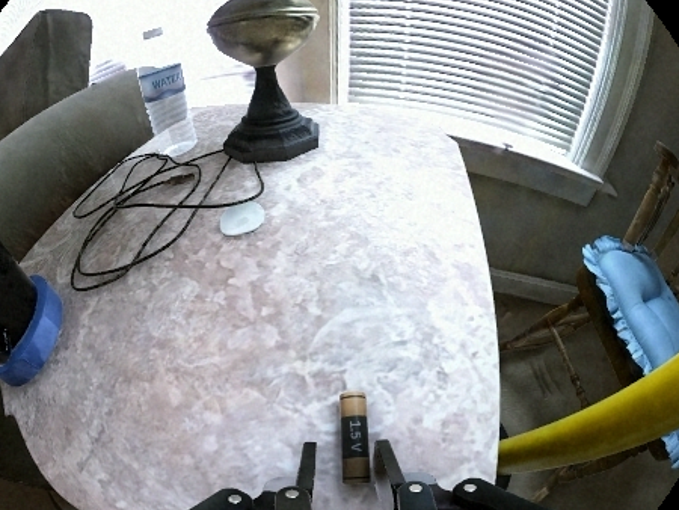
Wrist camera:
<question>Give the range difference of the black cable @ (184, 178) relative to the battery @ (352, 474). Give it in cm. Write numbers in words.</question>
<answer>nineteen centimetres</answer>
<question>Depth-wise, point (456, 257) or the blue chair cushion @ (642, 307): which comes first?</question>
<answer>point (456, 257)</answer>
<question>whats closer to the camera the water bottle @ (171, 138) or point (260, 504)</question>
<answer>point (260, 504)</answer>
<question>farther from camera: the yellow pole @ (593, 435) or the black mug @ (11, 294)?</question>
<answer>the yellow pole</answer>
